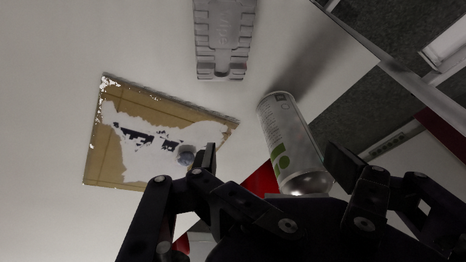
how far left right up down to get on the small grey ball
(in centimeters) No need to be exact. left by 11 centimeters and down by 11 centimeters
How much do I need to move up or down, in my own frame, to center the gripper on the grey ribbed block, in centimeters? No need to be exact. up by 8 centimeters
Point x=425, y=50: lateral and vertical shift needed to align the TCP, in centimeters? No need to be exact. right by 32 centimeters and up by 8 centimeters
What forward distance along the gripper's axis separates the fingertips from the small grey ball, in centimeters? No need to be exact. 17 centimeters
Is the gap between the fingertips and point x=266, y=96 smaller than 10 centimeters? nope
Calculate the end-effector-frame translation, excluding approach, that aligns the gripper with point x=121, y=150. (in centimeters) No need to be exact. left by 23 centimeters and down by 9 centimeters
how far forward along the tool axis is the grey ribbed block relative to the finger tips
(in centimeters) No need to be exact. 6 centimeters
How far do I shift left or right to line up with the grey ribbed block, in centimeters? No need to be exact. left by 4 centimeters
